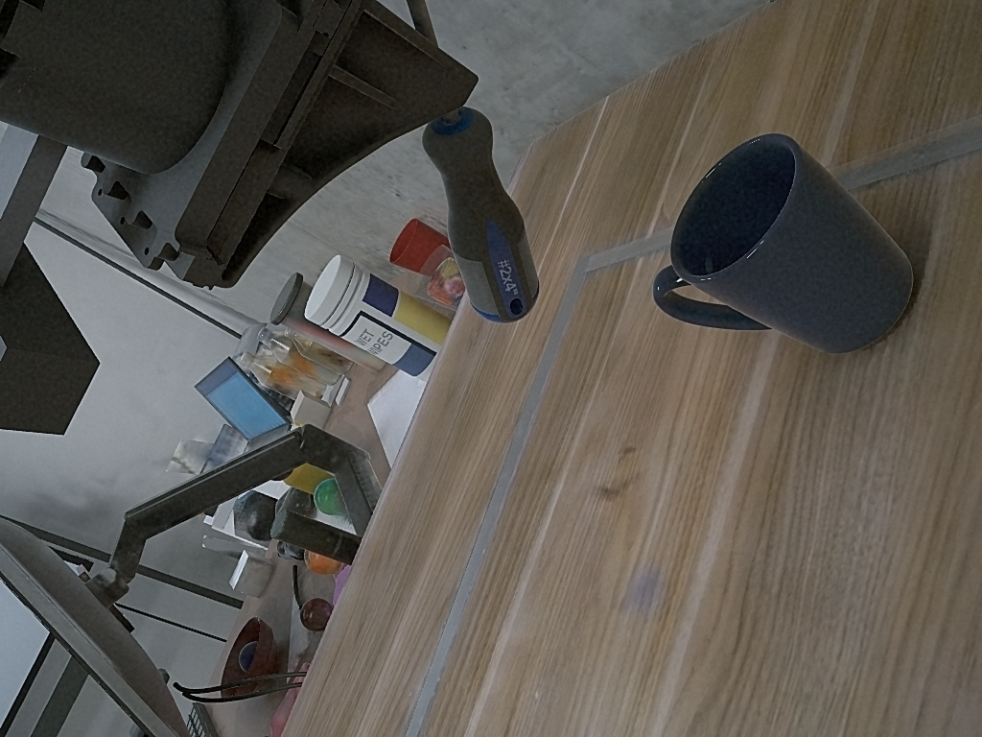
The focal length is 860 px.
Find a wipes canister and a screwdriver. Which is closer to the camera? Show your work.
Wipes canister: at (366, 310), depth ≈ 122.8 cm
Screwdriver: at (454, 151), depth ≈ 32.3 cm
Depths: 32.3 < 122.8
Closer to the camera: screwdriver
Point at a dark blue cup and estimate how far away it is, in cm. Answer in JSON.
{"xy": [792, 244], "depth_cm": 39.6}
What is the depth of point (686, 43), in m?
0.802
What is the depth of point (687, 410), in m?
0.557
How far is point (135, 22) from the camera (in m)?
0.212
